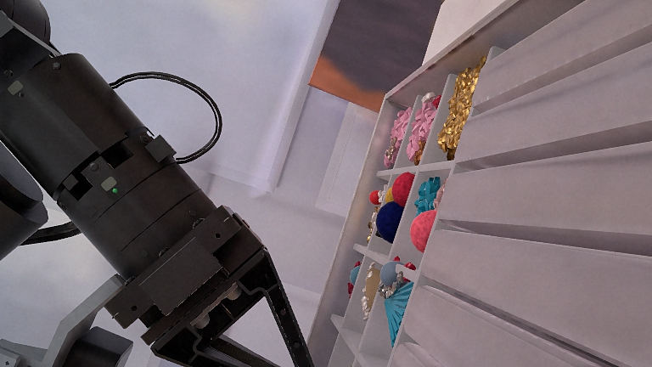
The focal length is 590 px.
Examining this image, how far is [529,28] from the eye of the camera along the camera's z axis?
0.204 meters

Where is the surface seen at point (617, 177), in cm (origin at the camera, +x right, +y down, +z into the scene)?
(5.6, -0.1, 11.5)

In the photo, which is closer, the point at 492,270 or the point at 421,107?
the point at 492,270

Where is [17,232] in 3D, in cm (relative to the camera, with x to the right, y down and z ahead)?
(-14.6, 2.3, 28.1)

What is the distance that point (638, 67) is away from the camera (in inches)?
4.71

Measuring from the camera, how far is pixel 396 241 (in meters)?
0.274

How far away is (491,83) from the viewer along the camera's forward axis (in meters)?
0.208

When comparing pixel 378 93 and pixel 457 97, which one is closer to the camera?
pixel 457 97

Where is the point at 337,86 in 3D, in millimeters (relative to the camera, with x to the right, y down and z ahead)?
(22, -190, 1157)

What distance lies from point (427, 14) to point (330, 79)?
25.1 cm

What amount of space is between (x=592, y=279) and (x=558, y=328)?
1.4 centimetres

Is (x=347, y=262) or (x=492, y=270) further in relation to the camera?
(x=347, y=262)

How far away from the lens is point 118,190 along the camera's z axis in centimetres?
26.9

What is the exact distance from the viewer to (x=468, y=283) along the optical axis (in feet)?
0.562

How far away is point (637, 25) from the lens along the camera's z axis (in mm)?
127

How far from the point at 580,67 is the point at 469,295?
0.227 feet

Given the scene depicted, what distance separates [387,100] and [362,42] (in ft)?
2.700

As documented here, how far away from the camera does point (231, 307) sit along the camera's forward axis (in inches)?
11.17

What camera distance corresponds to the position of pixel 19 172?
0.300 meters

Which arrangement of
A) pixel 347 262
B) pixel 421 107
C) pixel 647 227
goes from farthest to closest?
pixel 347 262 → pixel 421 107 → pixel 647 227

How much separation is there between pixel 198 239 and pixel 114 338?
0.098 meters

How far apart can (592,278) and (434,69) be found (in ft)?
0.617

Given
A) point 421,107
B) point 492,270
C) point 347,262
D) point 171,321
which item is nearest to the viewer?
point 492,270
